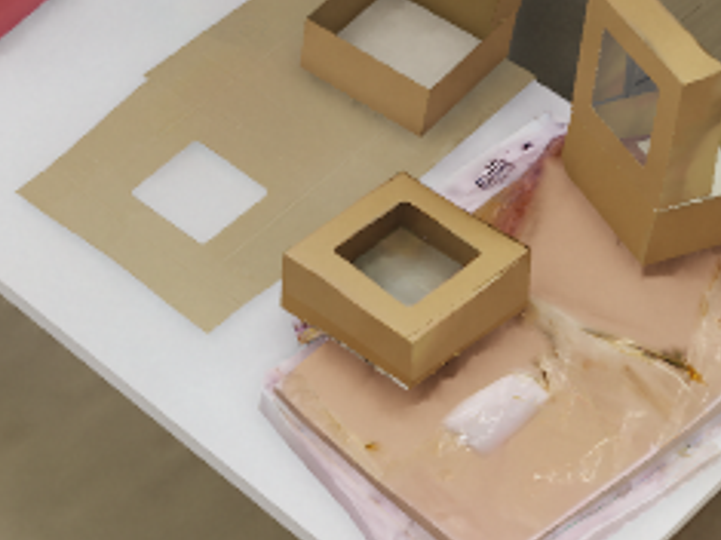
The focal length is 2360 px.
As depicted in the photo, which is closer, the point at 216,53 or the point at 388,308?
the point at 388,308

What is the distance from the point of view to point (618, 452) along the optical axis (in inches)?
83.96

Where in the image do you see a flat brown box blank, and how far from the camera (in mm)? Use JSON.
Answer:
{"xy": [253, 65], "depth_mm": 2449}

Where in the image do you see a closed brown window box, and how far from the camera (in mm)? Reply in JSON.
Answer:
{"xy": [427, 274], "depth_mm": 2132}

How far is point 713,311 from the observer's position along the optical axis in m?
2.255

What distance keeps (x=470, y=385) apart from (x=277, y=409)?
0.584ft

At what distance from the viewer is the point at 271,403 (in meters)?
2.134

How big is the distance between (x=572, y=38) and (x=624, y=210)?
486 millimetres

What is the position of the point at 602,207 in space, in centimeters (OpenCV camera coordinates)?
(23.4, -6.1, 229.6)

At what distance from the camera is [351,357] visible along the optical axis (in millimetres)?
2168

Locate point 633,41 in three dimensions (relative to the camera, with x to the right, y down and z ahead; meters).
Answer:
(0.247, -0.208, 2.155)

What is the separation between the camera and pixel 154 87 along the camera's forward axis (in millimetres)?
2411

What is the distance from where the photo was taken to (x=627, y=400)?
2.169 metres

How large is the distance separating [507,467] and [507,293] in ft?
0.534

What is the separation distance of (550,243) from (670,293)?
123 mm

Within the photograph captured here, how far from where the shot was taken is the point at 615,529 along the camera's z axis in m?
2.118

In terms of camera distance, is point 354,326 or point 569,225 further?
point 569,225

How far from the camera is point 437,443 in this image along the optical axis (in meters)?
2.113

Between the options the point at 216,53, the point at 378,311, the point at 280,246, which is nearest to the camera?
the point at 378,311
